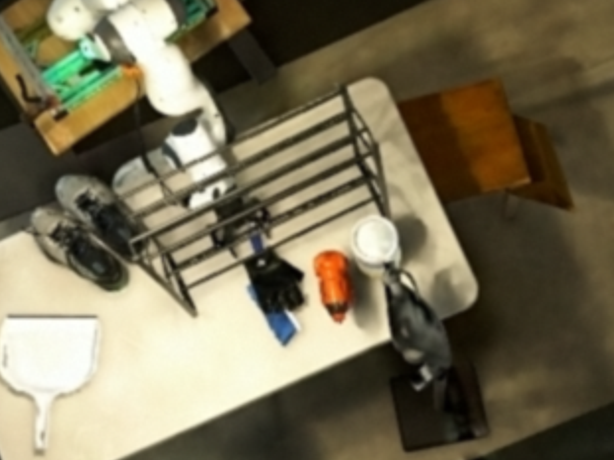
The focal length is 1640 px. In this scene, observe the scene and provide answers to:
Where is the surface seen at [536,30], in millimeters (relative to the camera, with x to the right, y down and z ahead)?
(677, -589, 4916)

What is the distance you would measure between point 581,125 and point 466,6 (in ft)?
1.625

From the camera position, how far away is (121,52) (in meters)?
3.559

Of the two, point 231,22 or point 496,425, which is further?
point 496,425

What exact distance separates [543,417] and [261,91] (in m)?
1.276

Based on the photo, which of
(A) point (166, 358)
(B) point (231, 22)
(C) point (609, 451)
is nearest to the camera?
(A) point (166, 358)

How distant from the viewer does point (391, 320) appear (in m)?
3.596

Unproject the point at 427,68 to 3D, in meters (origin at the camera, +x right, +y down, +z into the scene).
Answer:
(0.357, -0.481, 4.920)

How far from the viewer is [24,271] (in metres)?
4.005

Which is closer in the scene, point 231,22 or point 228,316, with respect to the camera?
point 228,316

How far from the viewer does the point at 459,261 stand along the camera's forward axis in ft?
12.888

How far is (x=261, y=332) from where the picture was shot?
12.897 feet

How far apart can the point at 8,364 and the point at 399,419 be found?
1245 millimetres

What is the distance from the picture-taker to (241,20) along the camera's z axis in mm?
4238

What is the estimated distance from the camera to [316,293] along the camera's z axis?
3939mm

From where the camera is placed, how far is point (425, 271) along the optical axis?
3930 millimetres

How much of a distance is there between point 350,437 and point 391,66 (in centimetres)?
111.4
